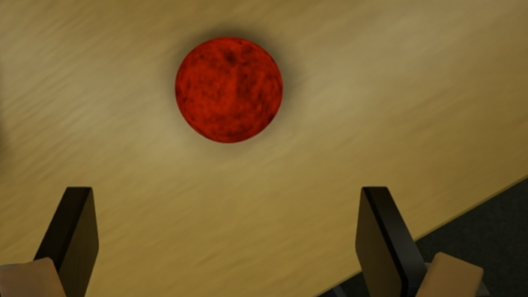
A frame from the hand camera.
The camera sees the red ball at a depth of 21 cm.
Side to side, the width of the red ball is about 4 cm.
